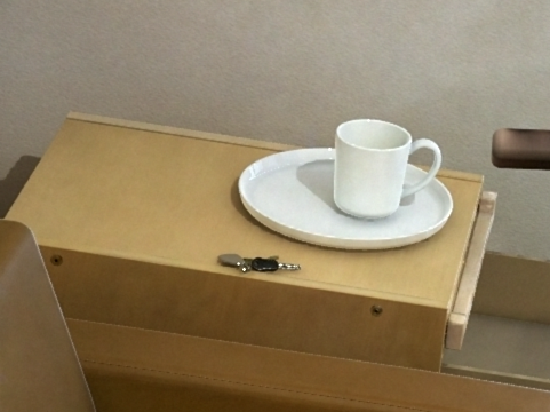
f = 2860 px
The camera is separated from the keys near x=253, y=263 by 11 feet.
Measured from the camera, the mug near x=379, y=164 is 11 feet away.
